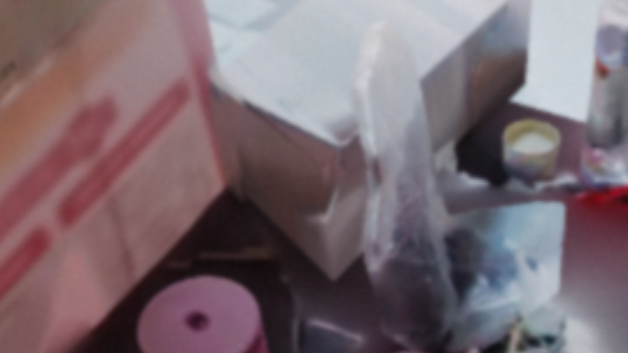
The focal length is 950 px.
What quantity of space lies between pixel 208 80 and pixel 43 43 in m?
0.209

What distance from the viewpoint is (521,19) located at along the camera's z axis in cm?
104.0

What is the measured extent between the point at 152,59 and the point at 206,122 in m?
0.107

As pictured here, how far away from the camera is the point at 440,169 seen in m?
1.014

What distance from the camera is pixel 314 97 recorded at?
89.0 cm

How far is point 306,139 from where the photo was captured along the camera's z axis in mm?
845

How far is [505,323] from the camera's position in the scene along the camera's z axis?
0.848m

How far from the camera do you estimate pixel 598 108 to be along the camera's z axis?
36.11 inches

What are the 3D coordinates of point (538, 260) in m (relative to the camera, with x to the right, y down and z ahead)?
(0.202, 0.076, 0.879)

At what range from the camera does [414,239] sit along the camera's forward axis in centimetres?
81.4

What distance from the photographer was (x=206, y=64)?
2.891 ft

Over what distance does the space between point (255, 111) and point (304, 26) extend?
139 millimetres

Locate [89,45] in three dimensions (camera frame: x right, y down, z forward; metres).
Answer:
(-0.180, -0.105, 0.751)
